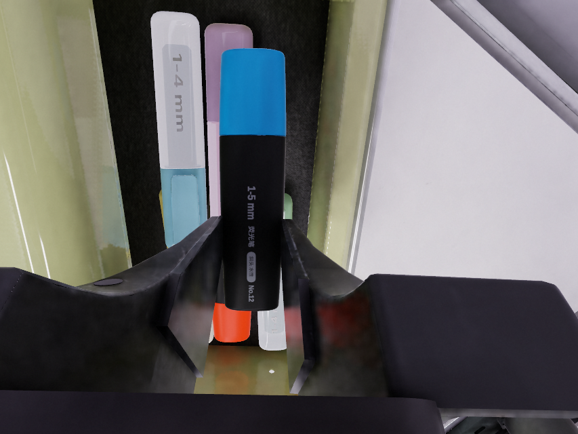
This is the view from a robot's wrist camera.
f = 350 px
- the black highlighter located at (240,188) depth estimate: 5 inches
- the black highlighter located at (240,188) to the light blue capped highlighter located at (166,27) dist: 3 inches
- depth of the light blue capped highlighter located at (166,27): 6 inches
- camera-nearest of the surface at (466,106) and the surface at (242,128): the surface at (242,128)
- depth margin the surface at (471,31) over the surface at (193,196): 4 inches
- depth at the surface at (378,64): 6 inches
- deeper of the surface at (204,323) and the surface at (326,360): the surface at (204,323)
